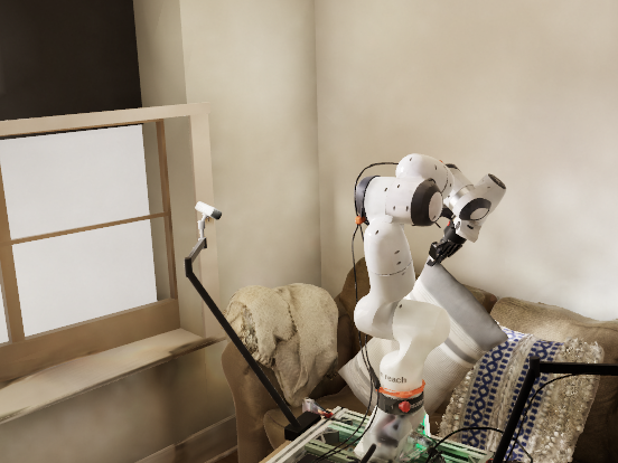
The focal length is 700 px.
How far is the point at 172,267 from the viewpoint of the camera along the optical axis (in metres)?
3.096

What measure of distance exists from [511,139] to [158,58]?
57.32 inches

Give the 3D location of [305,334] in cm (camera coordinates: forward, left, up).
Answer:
(274.5, 1.5, -40.6)

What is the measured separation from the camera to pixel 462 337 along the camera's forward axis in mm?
2073

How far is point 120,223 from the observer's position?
2.897m

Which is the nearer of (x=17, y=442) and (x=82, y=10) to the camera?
(x=17, y=442)

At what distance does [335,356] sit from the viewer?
2.774 metres

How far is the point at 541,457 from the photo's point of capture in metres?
2.193

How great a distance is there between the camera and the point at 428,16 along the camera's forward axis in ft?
9.253

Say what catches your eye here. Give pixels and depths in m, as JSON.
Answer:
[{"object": "cream throw blanket", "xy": [295, 329], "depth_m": 2.727}]

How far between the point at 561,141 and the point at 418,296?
875mm

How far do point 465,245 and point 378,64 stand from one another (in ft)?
2.847

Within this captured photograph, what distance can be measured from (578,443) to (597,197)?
2.816 ft

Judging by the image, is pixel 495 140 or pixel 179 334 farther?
pixel 179 334

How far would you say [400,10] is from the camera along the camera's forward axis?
2905 millimetres

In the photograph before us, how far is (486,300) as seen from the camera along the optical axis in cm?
267.5

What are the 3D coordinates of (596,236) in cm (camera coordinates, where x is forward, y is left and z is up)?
(253.8, -104.4, -1.8)

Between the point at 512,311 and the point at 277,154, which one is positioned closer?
the point at 512,311
